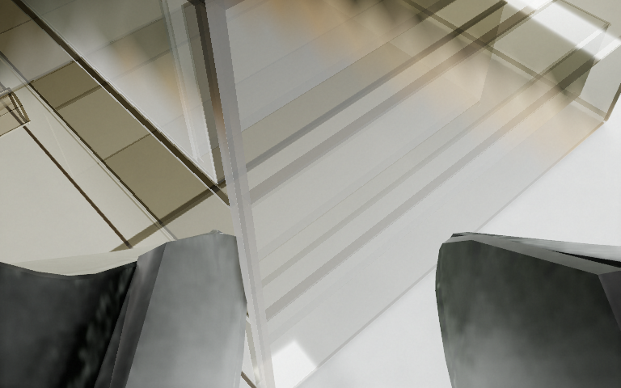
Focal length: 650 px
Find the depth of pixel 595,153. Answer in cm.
Roughly 19.1 centimetres from the viewpoint.
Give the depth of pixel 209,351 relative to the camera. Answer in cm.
Close to 7.4 centimetres.
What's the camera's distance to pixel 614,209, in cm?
The camera is 17.8 centimetres from pixel 614,209.
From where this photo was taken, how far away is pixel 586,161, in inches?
7.4 inches, roughly.
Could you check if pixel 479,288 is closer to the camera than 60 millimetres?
no
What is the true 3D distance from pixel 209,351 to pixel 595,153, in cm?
approx 15.4 centimetres
